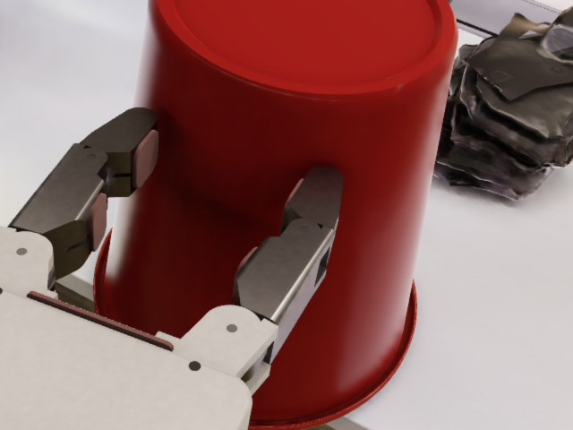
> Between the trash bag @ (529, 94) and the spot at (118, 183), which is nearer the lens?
the spot at (118, 183)
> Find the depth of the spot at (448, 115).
854 mm
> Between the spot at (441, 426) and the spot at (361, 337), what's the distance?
124 mm
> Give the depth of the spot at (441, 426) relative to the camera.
660 mm
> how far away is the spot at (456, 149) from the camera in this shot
842 mm
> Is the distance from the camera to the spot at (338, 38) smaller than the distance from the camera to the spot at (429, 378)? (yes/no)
yes
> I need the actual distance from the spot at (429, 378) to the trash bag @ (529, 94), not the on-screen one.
344 mm
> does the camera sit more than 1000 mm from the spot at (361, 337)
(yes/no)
no
